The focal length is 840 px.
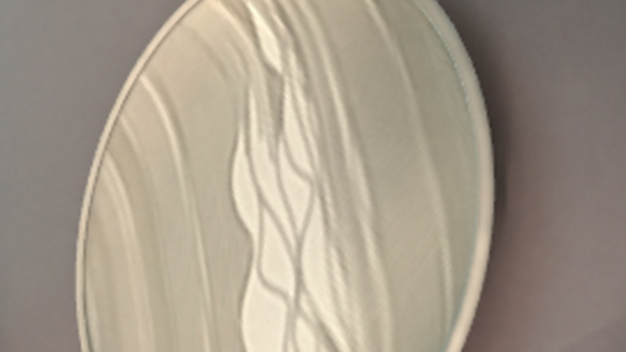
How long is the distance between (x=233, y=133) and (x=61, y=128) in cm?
13.8

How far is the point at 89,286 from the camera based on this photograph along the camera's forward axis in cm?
35.9

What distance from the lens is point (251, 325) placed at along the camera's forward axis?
0.299 meters

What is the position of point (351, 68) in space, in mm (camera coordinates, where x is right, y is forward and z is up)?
(13, 291, 36)

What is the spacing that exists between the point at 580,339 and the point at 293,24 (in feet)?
0.518

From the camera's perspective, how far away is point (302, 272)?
287mm

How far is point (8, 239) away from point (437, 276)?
0.905 feet

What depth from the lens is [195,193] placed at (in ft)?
1.100

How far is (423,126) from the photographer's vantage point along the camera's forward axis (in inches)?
10.38

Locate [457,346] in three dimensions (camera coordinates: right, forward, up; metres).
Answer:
(0.040, 0.226, -0.047)

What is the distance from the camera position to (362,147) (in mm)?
280

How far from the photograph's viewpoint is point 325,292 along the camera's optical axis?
10.93 inches

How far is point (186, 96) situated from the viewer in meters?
0.351

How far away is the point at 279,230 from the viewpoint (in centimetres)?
29.9

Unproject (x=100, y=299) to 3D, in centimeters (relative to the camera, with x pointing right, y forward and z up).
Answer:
(-8.8, 35.6, -5.2)
